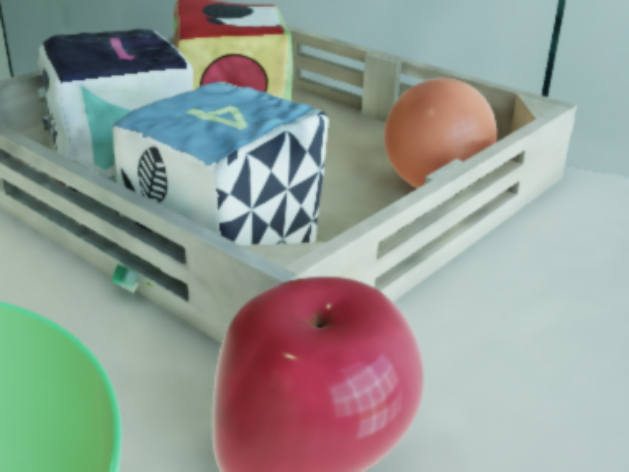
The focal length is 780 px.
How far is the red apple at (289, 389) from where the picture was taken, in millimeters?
250 millimeters
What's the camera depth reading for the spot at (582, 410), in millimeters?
341 millimeters
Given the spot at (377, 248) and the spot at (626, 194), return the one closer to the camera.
the spot at (377, 248)
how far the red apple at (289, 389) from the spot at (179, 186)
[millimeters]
150 millimeters
